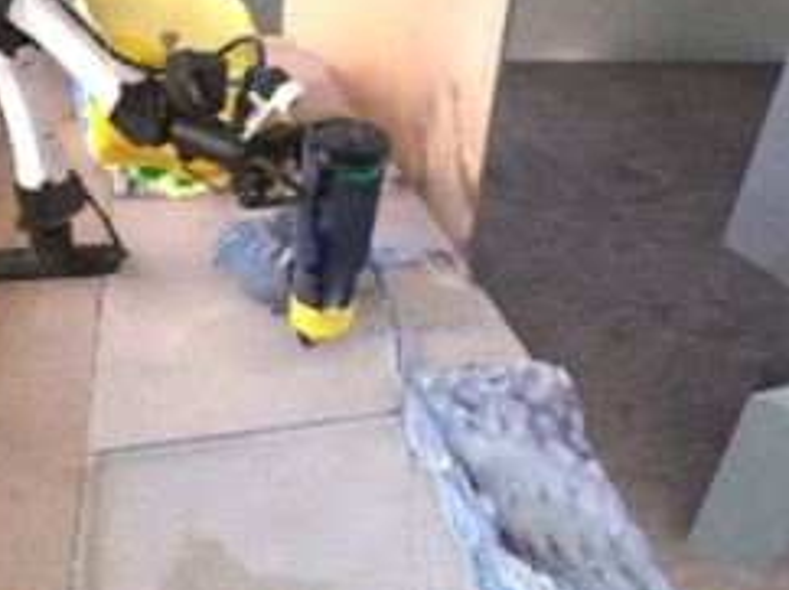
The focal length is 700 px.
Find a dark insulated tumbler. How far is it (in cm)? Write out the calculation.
Location: (327, 278)
Edge pixels: (293, 241), (368, 255)
Size in pixels = sqrt((368 - 293)**2 + (255 - 241)**2) = 76 px
Actual size ~ 8.9 cm
Distance from the camera = focal length * actual size / size in pixels = 700 * 8.9 / 76 = 82.0 cm
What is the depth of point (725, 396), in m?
2.289
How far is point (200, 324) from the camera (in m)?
1.005
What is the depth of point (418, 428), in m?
0.861
